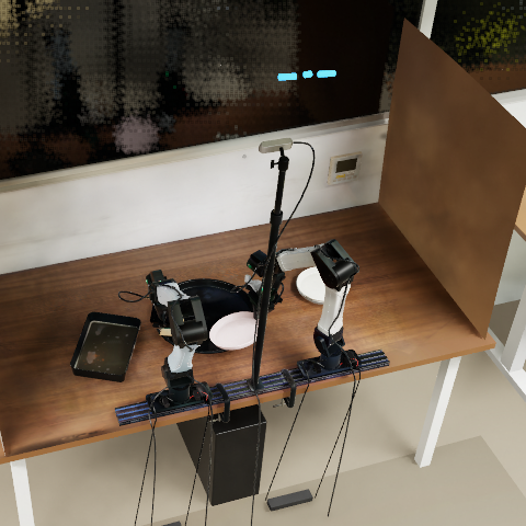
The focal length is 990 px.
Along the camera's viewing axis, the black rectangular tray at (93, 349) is 10.6 ft out.
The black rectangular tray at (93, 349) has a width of 0.6 ft.
